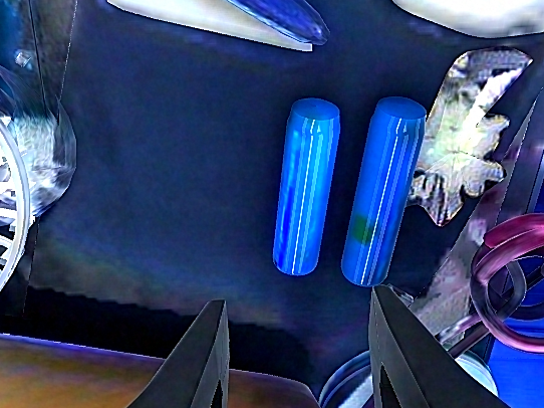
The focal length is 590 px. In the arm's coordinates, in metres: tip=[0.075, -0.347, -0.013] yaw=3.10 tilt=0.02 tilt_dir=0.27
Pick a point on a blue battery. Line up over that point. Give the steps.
Blue battery: pixel (394, 162)
Where the gripper would land: (298, 187)
Error right in the picture: about 0.025 m
Error up in the picture: about 0.008 m
Picture right, in the arm's axes = (cos(yaw), sin(yaw)) = (cos(3.10), sin(3.10)) = (-0.999, 0.042)
Picture up, in the arm's axes = (-sin(yaw), cos(yaw)) = (-0.042, -0.999)
Move = error right * picture right + error up * picture up = 0.025 * (-0.999, 0.042) + 0.008 * (-0.042, -0.999) = (-0.025, -0.007) m
Target = tip + move = (0.075, -0.347) + (-0.025, -0.007) = (0.050, -0.354) m
Length of the move = sqrt((-0.025)^2 + (-0.007)^2) = 0.026 m
Lined up to begin with (within 0.02 m)? 0.026 >= 0.02, so no
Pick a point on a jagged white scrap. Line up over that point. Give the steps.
Jagged white scrap: pixel (452, 118)
Where the gripper would land: (298, 187)
Error right in the picture: about 0.041 m
Error up in the picture: about 0.015 m
Picture right, in the arm's axes = (cos(yaw), sin(yaw)) = (cos(3.10), sin(3.10)) = (-0.999, 0.042)
Picture up, in the arm's axes = (-sin(yaw), cos(yaw)) = (-0.042, -0.999)
Move = error right * picture right + error up * picture up = 0.041 * (-0.999, 0.042) + 0.015 * (-0.042, -0.999) = (-0.042, -0.013) m
Target = tip + move = (0.075, -0.347) + (-0.042, -0.013) = (0.033, -0.360) m
Length of the move = sqrt((-0.042)^2 + (-0.013)^2) = 0.044 m
Lined up to begin with (within 0.02 m)? 0.044 >= 0.02, so no
